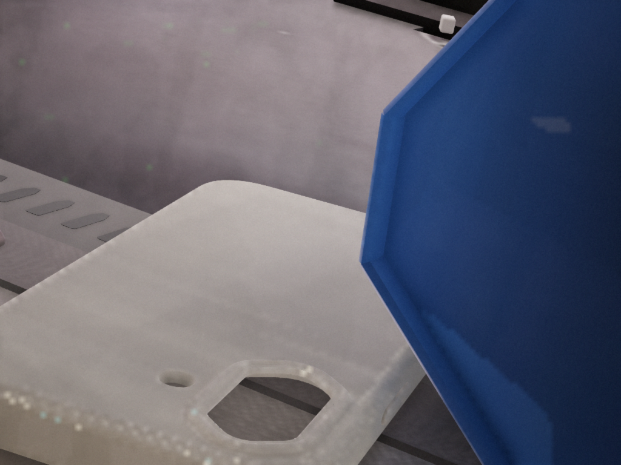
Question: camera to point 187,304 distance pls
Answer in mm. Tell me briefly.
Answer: The depth is 333 mm.

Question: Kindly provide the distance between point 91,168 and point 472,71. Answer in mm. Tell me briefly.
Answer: 191 mm or so.

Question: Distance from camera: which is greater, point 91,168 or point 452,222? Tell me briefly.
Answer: My answer is point 91,168.

